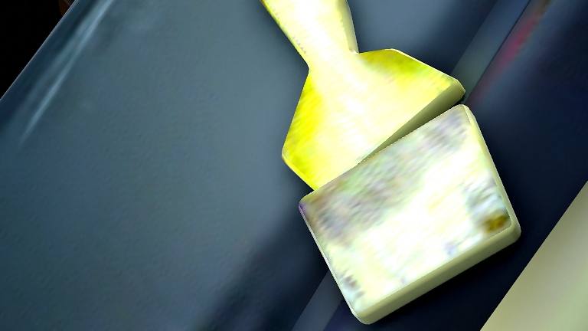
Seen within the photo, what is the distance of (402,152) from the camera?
2.219ft

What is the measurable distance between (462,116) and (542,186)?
1.40 inches

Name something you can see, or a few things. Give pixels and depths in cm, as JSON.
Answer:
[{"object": "yellow brush", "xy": [383, 224], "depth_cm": 66.7}]

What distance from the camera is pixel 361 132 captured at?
690mm

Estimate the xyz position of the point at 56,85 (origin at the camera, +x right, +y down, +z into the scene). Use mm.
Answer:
(-90, -30, 762)

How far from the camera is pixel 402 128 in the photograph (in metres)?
0.685

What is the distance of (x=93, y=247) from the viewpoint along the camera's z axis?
2.382 ft

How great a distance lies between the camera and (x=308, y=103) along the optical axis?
70.3cm

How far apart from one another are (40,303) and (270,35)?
0.129 metres

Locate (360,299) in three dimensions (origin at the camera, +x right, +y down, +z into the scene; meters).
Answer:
(0.022, 0.044, 0.659)

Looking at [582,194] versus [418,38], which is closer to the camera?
[582,194]

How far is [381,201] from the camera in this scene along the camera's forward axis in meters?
0.671

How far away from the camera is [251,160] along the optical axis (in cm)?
71.8

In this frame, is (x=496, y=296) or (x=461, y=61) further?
(x=461, y=61)

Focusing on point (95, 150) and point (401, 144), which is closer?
point (401, 144)

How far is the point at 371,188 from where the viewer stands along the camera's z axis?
0.675 m

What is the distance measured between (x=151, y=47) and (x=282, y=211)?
0.093 meters

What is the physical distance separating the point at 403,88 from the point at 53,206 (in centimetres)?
14.2
